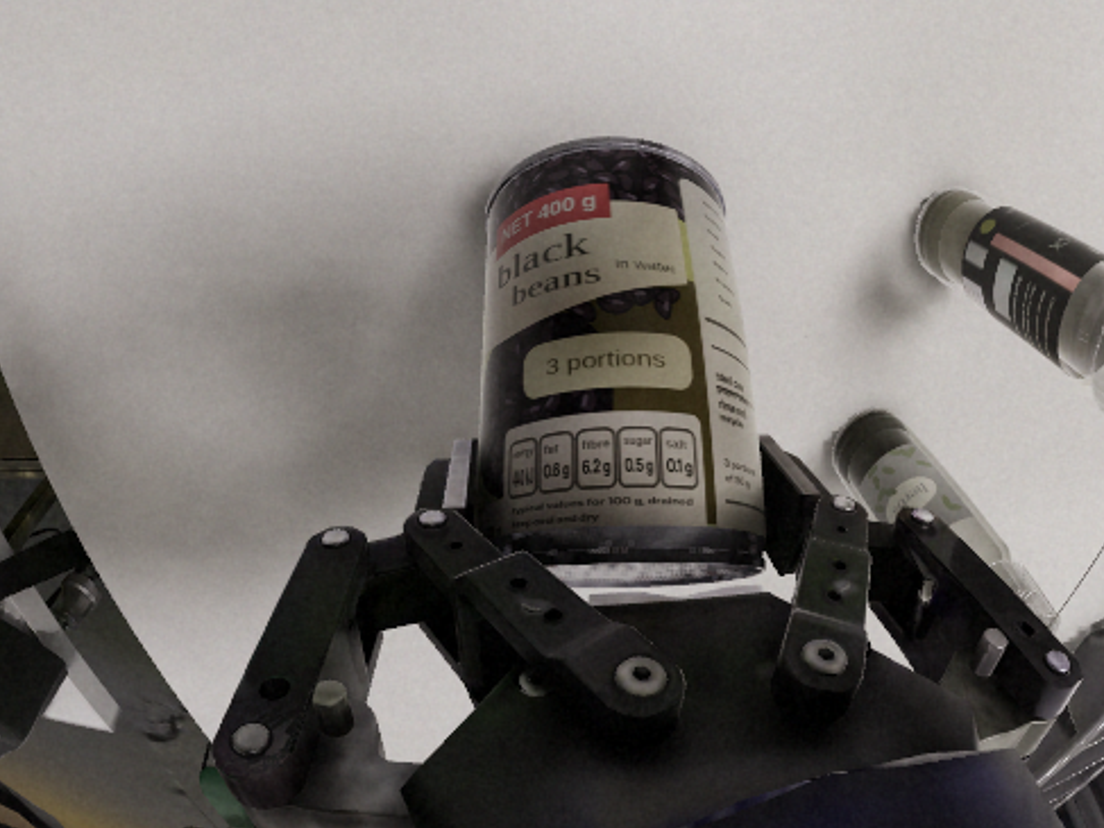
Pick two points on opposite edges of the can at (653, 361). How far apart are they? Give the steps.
Real size ~ 6.5 cm
Edges: (483, 361), (750, 361)
Size in the image = 750 - 483 = 267 px
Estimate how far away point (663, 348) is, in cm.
12.4
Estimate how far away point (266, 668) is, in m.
0.08
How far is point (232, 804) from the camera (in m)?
1.12
